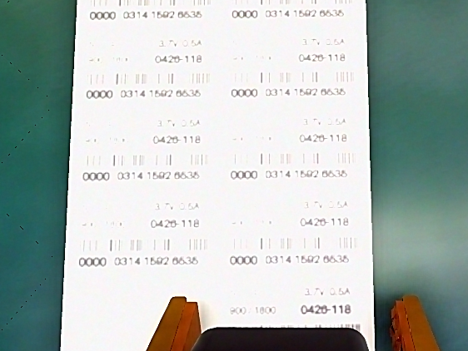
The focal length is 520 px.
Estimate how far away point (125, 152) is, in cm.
16.5
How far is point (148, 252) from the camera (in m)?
0.161
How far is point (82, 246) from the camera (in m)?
0.161
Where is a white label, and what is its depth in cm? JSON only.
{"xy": [126, 230], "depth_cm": 16.2}
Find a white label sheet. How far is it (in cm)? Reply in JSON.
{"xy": [108, 323], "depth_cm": 15.8}
